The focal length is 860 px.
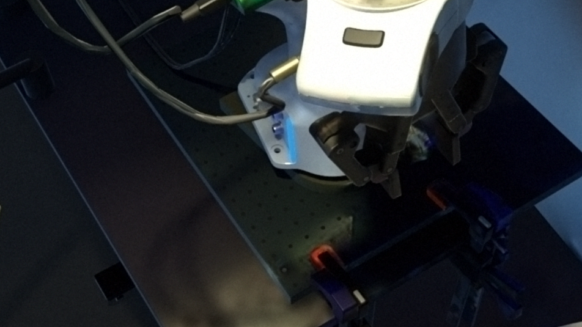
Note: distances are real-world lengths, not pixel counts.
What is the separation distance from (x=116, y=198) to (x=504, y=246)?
519mm

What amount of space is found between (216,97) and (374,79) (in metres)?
0.828

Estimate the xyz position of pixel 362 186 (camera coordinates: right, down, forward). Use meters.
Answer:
(0.095, 0.031, 1.150)

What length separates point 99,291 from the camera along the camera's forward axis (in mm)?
2352

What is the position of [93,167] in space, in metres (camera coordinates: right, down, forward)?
(-0.278, 0.006, 1.202)

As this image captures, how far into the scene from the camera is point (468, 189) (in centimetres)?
112.0

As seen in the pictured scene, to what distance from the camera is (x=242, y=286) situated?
3.573ft

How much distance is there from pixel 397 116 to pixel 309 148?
1.758 feet

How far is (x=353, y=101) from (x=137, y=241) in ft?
2.439

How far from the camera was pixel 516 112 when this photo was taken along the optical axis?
1242 mm

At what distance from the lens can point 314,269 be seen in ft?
3.539

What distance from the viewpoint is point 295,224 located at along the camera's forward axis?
1117 millimetres

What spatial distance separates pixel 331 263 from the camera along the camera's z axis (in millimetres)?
1063

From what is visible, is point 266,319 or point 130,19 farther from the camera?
point 130,19

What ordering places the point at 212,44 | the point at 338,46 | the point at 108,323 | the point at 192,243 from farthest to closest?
1. the point at 108,323
2. the point at 212,44
3. the point at 192,243
4. the point at 338,46

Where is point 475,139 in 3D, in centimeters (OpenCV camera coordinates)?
(25.7, -3.4, 121.7)

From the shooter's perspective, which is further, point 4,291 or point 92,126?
point 4,291

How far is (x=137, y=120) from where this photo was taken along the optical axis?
1.250 metres

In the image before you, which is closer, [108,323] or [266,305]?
[266,305]

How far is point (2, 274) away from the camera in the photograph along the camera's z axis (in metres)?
2.397

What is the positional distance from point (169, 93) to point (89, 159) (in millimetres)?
150

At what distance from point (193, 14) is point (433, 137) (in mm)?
714

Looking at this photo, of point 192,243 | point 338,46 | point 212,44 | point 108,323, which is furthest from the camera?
point 108,323
